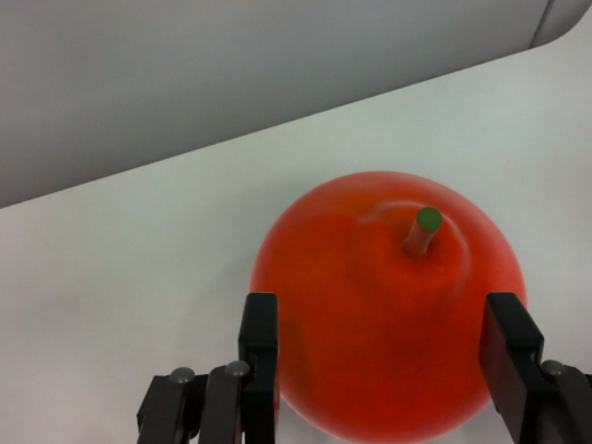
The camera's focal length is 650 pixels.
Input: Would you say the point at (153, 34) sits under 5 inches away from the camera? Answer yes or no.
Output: no
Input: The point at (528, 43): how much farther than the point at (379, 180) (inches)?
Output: 5.9
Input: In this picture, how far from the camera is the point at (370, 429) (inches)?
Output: 7.1
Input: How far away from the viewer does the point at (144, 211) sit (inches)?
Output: 10.4
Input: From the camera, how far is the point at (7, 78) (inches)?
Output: 9.5
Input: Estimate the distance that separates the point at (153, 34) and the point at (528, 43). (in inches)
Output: 7.9
